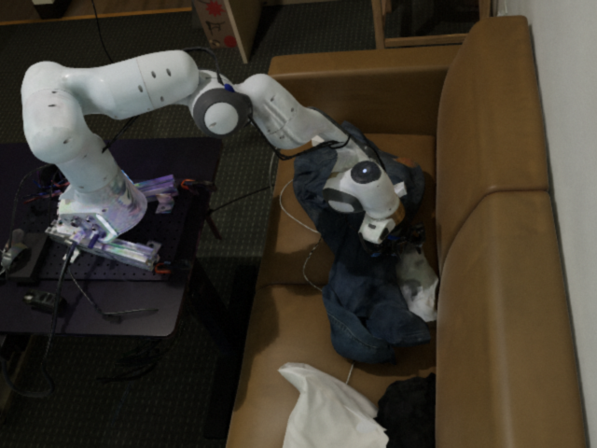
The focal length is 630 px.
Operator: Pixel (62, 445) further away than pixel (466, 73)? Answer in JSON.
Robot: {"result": true}
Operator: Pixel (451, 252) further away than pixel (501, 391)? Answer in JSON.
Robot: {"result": true}
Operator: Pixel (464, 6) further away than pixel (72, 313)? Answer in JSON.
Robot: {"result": true}
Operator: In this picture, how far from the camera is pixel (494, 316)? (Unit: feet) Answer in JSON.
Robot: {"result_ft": 3.8}
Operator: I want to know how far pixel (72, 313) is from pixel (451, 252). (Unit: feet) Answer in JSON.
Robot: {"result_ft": 2.9}
